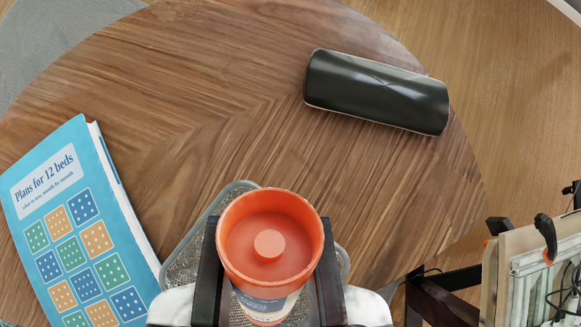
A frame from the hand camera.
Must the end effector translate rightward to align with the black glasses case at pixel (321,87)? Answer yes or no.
yes
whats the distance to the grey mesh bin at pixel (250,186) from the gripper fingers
103 mm
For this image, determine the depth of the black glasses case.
298 mm
